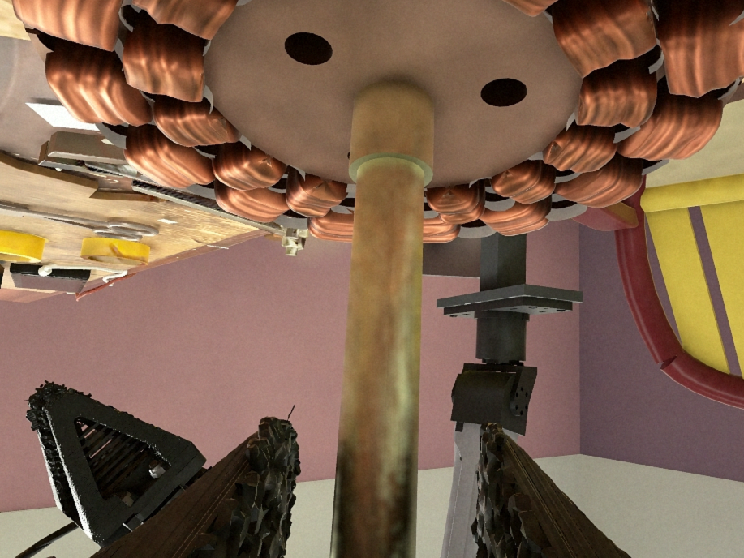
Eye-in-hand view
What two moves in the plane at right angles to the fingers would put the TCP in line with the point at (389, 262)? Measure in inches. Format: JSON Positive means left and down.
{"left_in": 0.0, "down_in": -1.2}

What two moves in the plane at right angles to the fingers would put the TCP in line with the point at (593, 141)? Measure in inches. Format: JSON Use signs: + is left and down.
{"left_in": -1.7, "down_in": -1.7}

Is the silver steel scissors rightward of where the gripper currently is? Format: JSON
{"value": false}

